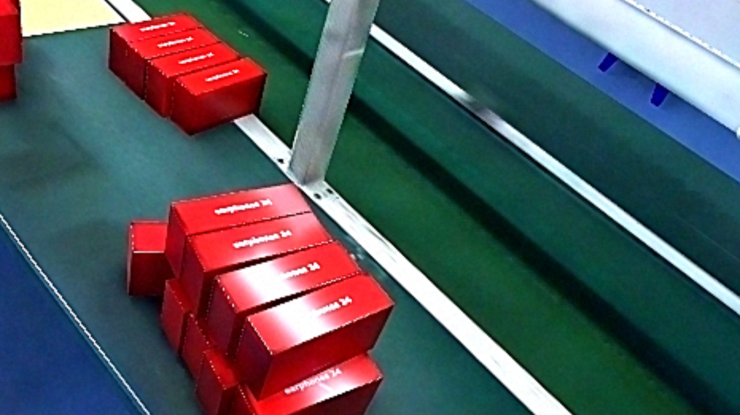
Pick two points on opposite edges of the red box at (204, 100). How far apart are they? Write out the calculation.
Real size ≈ 13.3 cm
Edges: (172, 110), (265, 83)
Size in the image = sqrt((265 - 172)^2 + (110 - 83)^2) = 97 px
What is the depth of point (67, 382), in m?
1.214
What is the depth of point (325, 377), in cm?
56.7
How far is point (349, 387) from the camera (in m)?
0.566
